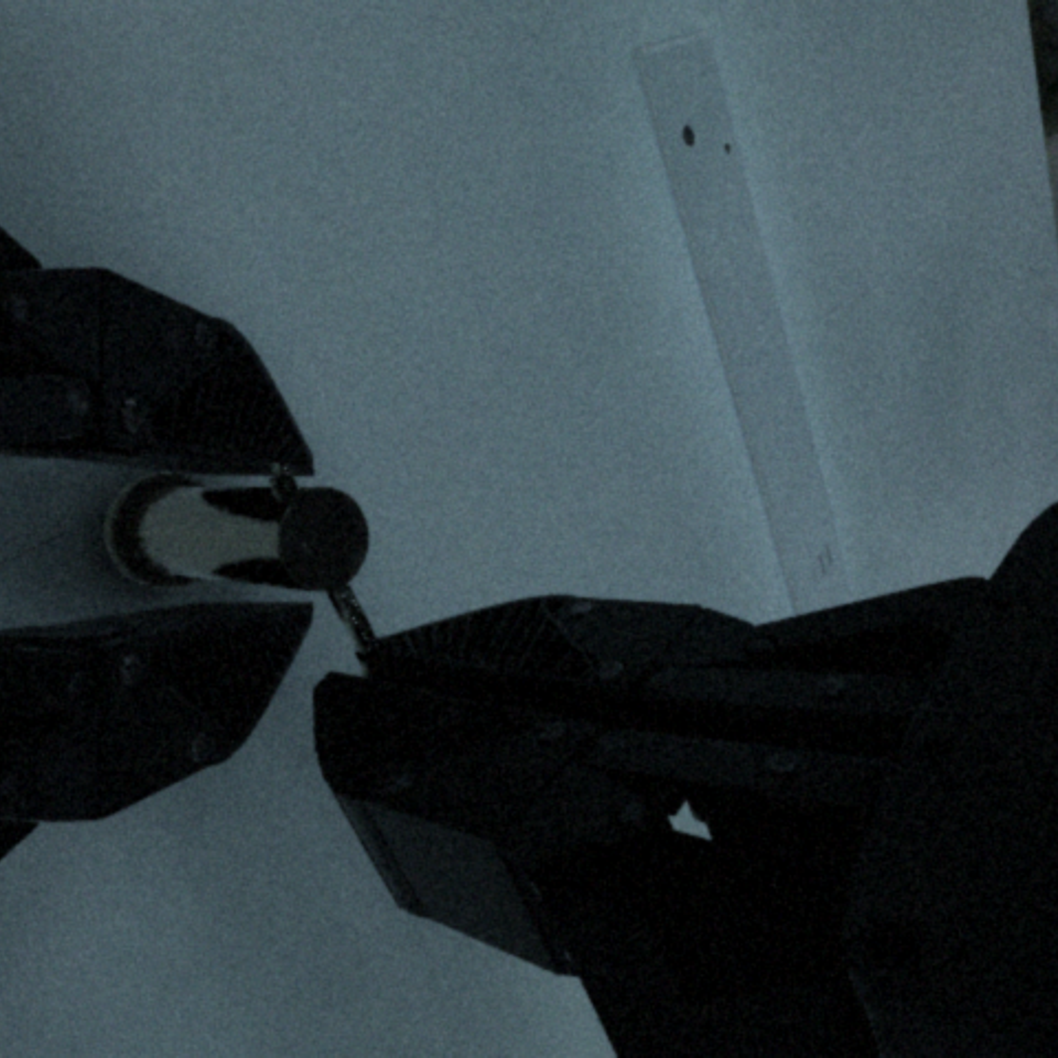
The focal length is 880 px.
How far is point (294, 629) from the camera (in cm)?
18.3
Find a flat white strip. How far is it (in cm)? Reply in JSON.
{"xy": [702, 197], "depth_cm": 37.0}
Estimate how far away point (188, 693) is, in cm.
14.5
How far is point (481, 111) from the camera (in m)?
0.280
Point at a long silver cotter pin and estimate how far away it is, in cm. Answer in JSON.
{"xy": [347, 600], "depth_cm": 17.1}
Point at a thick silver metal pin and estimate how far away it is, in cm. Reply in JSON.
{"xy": [274, 538], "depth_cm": 15.6}
